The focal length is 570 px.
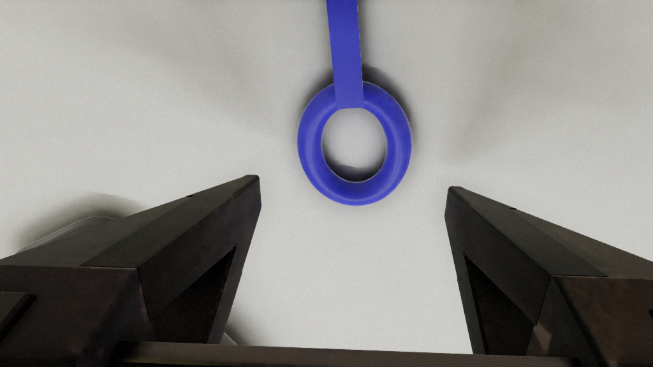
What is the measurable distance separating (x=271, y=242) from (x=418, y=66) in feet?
0.271

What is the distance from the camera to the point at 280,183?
0.634 feet

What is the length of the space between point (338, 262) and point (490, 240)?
3.54 inches

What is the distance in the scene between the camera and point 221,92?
0.578 feet

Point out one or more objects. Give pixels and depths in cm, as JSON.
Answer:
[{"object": "blue ring-ended strip", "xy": [339, 13], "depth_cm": 15.2}]

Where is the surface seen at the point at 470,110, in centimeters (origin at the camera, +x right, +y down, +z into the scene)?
(4.4, -2.2, 17.5)

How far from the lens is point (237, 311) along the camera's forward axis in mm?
228

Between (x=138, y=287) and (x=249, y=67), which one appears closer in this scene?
(x=138, y=287)

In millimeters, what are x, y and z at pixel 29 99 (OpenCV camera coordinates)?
(-94, -27, 181)

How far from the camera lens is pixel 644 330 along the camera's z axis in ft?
0.276

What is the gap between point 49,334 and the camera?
0.260 ft

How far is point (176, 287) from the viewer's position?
0.109m

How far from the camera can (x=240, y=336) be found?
23.6cm

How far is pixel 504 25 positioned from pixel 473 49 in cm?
1.0

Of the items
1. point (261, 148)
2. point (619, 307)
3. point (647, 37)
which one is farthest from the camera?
point (261, 148)

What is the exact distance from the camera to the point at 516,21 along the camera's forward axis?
16.0 cm

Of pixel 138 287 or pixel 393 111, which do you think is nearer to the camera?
pixel 138 287
